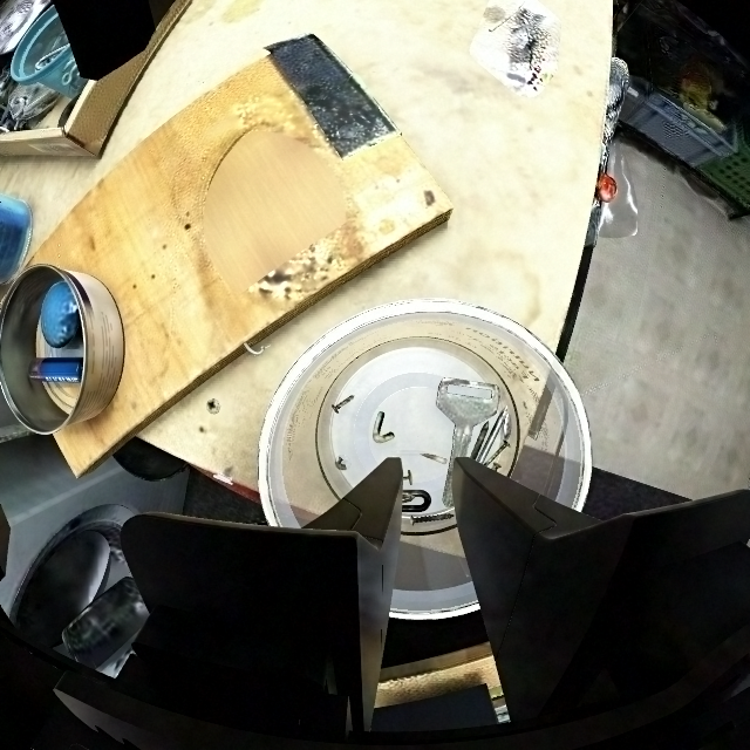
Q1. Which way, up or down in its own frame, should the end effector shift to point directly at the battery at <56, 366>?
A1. up

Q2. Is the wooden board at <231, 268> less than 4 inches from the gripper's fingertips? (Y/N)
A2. N

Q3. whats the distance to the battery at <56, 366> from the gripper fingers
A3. 20 centimeters

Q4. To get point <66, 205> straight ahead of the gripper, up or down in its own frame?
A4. up

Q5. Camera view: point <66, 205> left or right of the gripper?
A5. left

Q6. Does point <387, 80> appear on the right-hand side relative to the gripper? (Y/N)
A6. N

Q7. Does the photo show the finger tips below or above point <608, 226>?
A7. below

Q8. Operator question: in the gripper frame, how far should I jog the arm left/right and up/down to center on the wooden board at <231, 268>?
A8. left by 8 centimeters; up by 6 centimeters

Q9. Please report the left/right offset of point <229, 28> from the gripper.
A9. left by 12 centimeters

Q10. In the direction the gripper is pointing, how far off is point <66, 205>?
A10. 10 centimeters

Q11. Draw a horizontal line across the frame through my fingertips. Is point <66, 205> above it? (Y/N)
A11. Y

